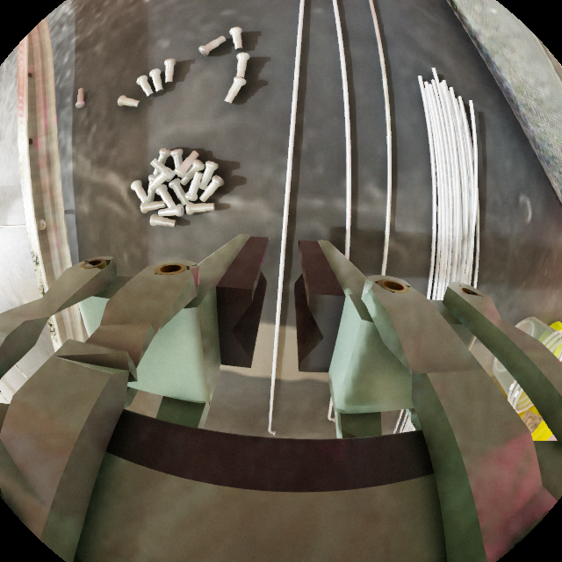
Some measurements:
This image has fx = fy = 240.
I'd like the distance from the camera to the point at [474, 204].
It's 9.7 cm away.
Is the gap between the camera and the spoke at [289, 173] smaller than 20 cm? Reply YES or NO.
YES
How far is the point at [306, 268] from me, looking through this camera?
It's 6.3 cm away.
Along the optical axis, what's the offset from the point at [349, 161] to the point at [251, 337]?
-3.7 cm.
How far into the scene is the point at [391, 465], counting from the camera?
1.5 cm.
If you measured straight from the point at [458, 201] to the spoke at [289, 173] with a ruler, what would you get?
They're about 8.9 cm apart.
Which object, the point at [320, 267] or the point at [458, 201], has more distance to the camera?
It's the point at [458, 201].
